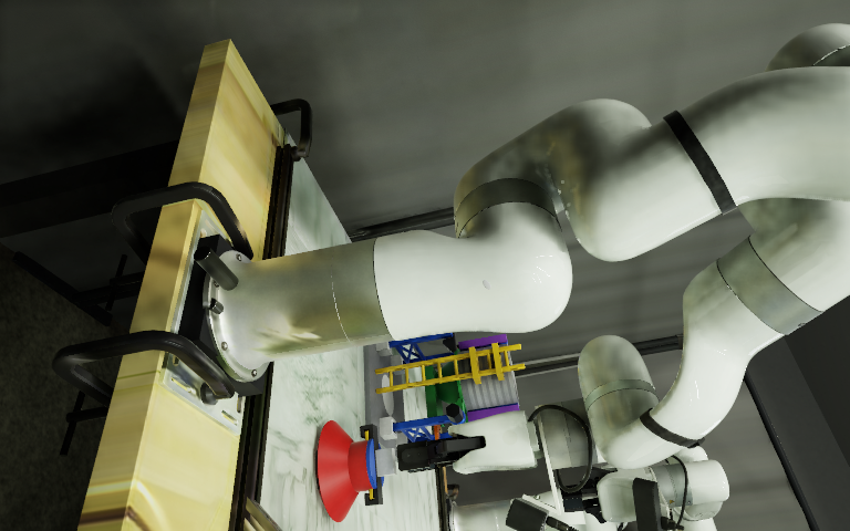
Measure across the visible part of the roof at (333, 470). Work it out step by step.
True size ≈ 6.3 cm
Edges: (315, 472), (366, 469)
Size in the image = √((366 − 315)² + (472 − 469)²) = 51 px
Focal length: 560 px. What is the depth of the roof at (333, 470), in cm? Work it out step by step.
Distance = focal length × true size / size in the image = 560 × 6.3 / 51 = 69.2 cm
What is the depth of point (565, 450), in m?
0.66
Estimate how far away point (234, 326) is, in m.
0.49
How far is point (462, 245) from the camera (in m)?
0.47
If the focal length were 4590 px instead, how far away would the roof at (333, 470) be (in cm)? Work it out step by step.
Distance = focal length × true size / size in the image = 4590 × 6.3 / 51 = 567.0 cm
